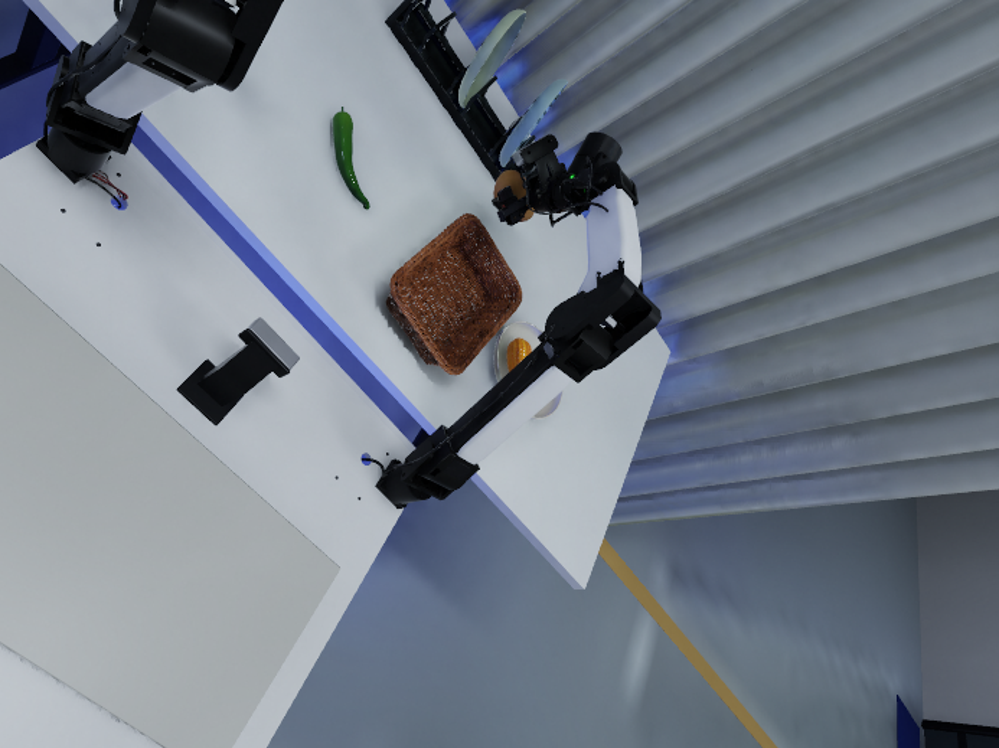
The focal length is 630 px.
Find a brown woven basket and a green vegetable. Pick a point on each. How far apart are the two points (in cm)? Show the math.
Brown woven basket: pixel (457, 242), depth: about 115.7 cm
Green vegetable: pixel (348, 170), depth: about 101.0 cm
Difference across the image: about 19.2 cm
Depth difference = 115.7 - 101.0 = 14.7 cm
Total distance = sqrt(difference across the image^2 + depth difference^2) = sqrt(19.2^2 + 14.7^2) = 24.2 cm
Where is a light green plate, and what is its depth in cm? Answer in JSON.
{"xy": [473, 75], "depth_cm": 113.4}
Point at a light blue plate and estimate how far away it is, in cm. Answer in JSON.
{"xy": [544, 95], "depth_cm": 116.2}
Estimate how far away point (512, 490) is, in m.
1.150
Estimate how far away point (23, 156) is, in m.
0.721
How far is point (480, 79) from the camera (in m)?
1.284
